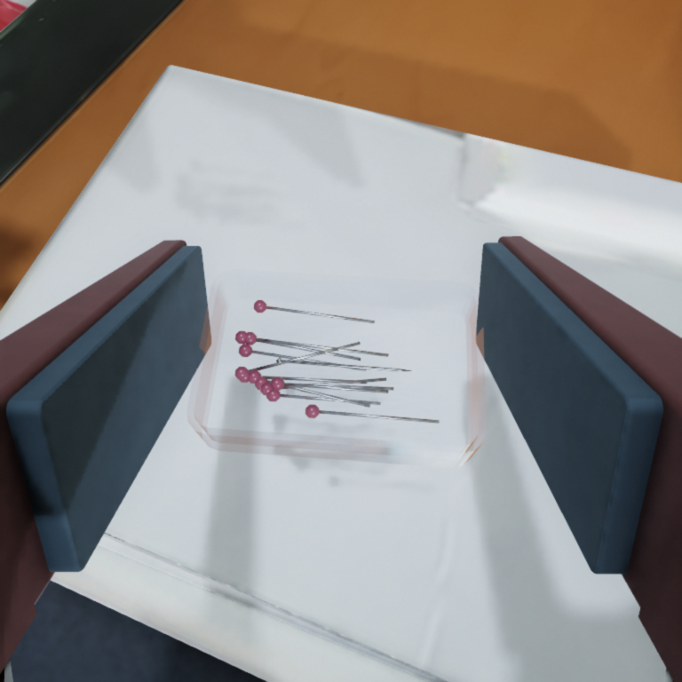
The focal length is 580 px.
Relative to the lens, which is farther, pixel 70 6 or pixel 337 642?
pixel 70 6

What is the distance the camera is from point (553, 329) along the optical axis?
67 millimetres

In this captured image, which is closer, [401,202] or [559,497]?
[559,497]

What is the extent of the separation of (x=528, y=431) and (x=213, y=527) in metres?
0.08

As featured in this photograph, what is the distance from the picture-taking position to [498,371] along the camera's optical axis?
3.65 inches

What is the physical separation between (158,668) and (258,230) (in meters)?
0.13

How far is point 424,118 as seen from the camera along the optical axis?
256 millimetres

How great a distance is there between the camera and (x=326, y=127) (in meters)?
0.18

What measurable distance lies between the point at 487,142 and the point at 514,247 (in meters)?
0.09

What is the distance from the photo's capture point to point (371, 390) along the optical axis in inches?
4.20

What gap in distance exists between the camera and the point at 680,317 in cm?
15.1

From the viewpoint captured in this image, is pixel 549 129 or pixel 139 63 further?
pixel 139 63

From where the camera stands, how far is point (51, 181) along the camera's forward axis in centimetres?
24.4

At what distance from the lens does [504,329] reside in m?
0.09

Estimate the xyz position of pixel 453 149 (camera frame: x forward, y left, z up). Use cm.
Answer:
(17.3, -3.4, 5.7)

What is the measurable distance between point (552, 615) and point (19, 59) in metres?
0.31

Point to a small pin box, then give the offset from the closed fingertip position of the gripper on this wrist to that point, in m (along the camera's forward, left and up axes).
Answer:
[225, 416], offset (-0.003, 0.022, -0.023)

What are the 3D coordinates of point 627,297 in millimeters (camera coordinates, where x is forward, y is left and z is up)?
(154, -76, 12)
